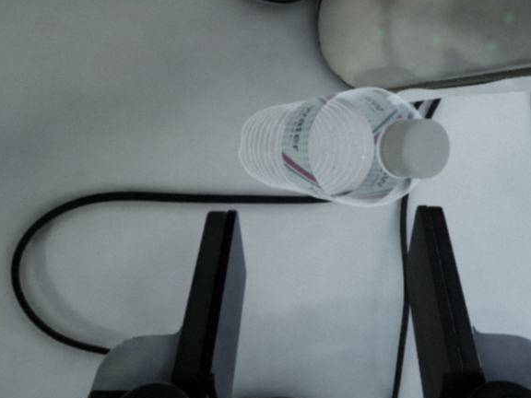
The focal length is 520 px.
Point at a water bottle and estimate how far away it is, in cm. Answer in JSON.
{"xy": [323, 151], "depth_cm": 25.6}
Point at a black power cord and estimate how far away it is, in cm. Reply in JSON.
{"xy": [15, 280], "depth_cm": 32.5}
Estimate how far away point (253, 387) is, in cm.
41.8
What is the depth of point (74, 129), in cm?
34.6
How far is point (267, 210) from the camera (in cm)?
40.9
